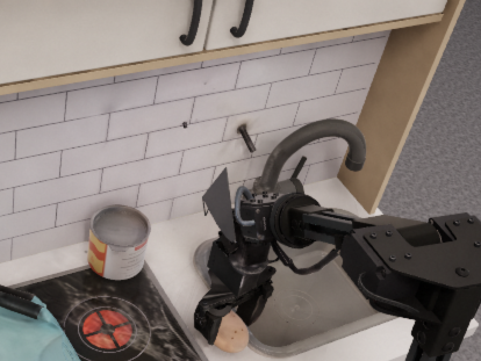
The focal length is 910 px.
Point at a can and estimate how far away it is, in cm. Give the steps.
Position in the image: (107, 237)
Edge pixels: (116, 279), (121, 204)
Apparent size = sqrt((121 - 116)^2 + (279 - 204)^2) = 75 px
Physical size: about 8.4 cm
Depth = focal length * physical size / apparent size = 910 * 8.4 / 75 = 101.9 cm
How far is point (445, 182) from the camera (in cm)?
229.8
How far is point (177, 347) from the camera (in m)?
0.960
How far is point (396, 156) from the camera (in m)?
1.106
